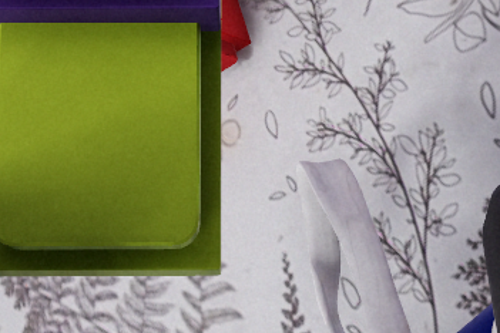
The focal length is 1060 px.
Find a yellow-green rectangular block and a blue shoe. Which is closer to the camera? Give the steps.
Yellow-green rectangular block: at (80, 199), depth ≈ 13.5 cm
Blue shoe: at (328, 226), depth ≈ 24.4 cm
Depths: 13.5 < 24.4
Answer: yellow-green rectangular block
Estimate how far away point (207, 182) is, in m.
0.140
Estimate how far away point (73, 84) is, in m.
0.138
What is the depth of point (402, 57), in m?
0.271
